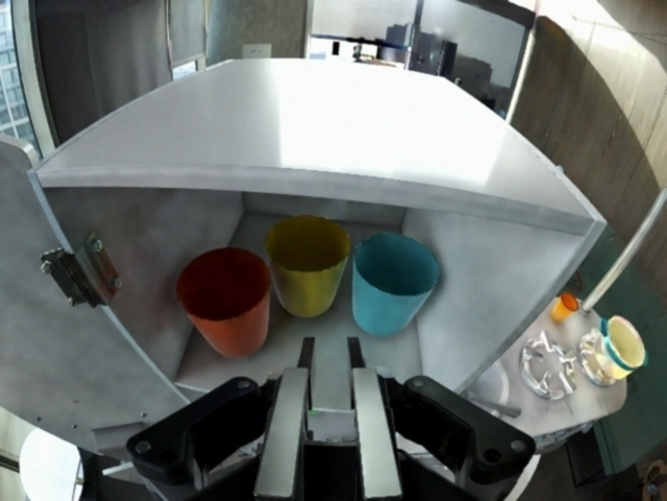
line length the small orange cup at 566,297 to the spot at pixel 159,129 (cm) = 71
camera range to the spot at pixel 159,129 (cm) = 11
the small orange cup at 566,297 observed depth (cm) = 50
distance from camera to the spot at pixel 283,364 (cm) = 26
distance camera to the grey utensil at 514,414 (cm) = 34
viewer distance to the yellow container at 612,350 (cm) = 36
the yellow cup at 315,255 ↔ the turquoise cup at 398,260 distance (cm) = 9
